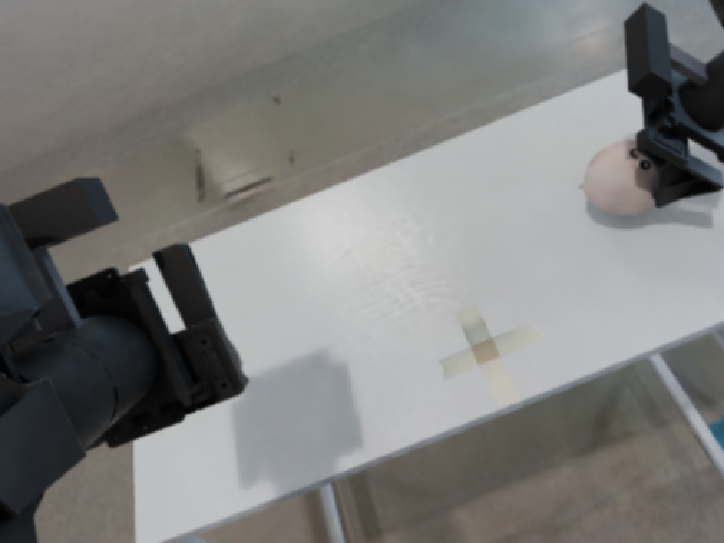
**For the pink dumpling toy @ (630,191) and the spot at pixel (582,99), which is farther from the camera?**
spot at pixel (582,99)

**Of the spot at pixel (449,444) and the spot at pixel (397,199), which lies nearer to the camera?**
spot at pixel (397,199)

**Estimate, in the real 3D scene, the distance from the spot at pixel (582,99) to the pink dumpling toy @ (630,191). (in meters)**
0.253

**Compute the depth of the spot at pixel (308,454) in camera coordinates. (in meters)**
0.658

**Does the gap between the lens and the spot at pixel (20,221) exceed 0.2 metres? True or false?**
True.

**Can you tell me which is farther away, the spot at pixel (89,381) or the spot at pixel (528,477)?**
spot at pixel (528,477)

**Measure how far the spot at pixel (89,381) and the spot at pixel (308,454) are from each other. (in meters)**
0.389

